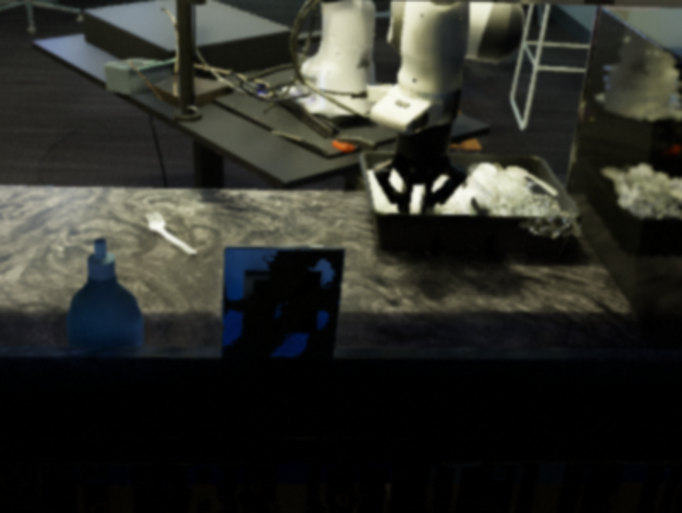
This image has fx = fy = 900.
Query: What is the true 3D distance from the surface at (x=316, y=218) to the black container at (x=496, y=241)? [cm] A rough figure will do.
Result: 28
Query: What is the true 3D distance from the soap bottle at (x=89, y=318) to the surface at (x=604, y=441)? [cm] A rough figure will do.
Result: 56
Query: What is the true 3D distance from the pale box at (x=127, y=74) to the white plastic utensils at (x=538, y=205)? [cm] A rough figure will do.
Result: 114
Query: What is the true 3D distance from the surface at (x=612, y=96) to the surface at (x=177, y=194)? [cm] A rough figure will do.
Result: 69
